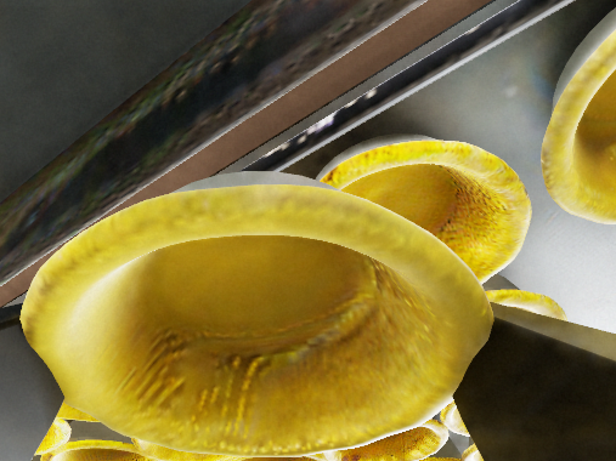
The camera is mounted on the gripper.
<question>From where this photo was taken, how far away is the yellow tart shell at <188, 342>?</question>
<answer>8.6 cm</answer>
<question>For a 3 cm opening, is the yellow tart shell at <188, 342> narrow enough? (yes/no)</question>
<answer>no</answer>
